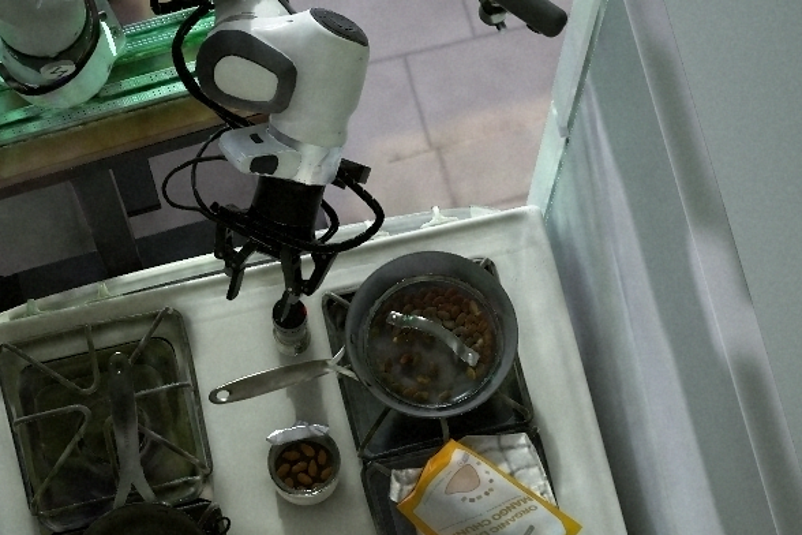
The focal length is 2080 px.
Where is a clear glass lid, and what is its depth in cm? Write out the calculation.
Location: (441, 347)
Edges: (362, 341), (501, 341)
Size in pixels = 501 - 362 = 139 px
Actual size ≈ 16.7 cm
Depth = focal length · actual size / size in pixels = 2080 · 16.7 / 139 = 249.9 cm
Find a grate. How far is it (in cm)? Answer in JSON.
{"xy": [11, 345], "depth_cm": 246.9}
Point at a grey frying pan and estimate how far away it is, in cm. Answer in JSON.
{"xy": [366, 292], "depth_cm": 249.4}
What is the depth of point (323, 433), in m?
2.444
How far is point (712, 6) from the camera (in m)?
2.012
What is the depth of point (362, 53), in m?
2.213
